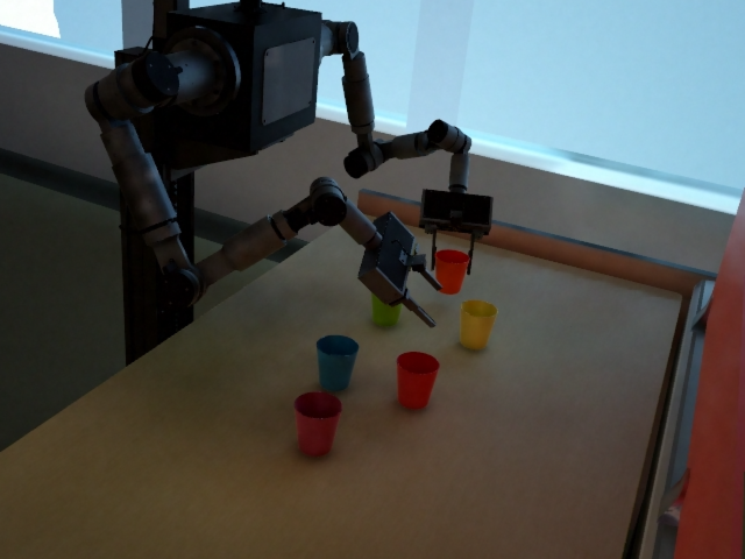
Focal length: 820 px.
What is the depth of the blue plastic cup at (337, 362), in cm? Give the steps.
Physical size ≈ 10.2 cm
Edge pixels: (337, 335), (337, 391)
Apparent size = 391 − 335 = 56 px
Depth = focal length × physical size ÷ apparent size = 820 × 10.2 ÷ 56 = 149.4 cm
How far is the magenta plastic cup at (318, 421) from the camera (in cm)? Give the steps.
Physical size ≈ 10.3 cm
Edge pixels: (318, 391), (318, 456)
Apparent size = 456 − 391 = 65 px
Depth = focal length × physical size ÷ apparent size = 820 × 10.3 ÷ 65 = 129.9 cm
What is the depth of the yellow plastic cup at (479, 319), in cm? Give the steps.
Physical size ≈ 10.2 cm
Edge pixels: (479, 300), (479, 349)
Apparent size = 349 − 300 = 49 px
Depth = focal length × physical size ÷ apparent size = 820 × 10.2 ÷ 49 = 170.7 cm
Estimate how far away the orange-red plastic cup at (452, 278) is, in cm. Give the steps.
Physical size ≈ 10.3 cm
Edge pixels: (452, 250), (452, 294)
Apparent size = 294 − 250 = 44 px
Depth = focal length × physical size ÷ apparent size = 820 × 10.3 ÷ 44 = 192.0 cm
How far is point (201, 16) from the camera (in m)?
1.460
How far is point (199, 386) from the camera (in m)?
1.451
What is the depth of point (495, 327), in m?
1.762
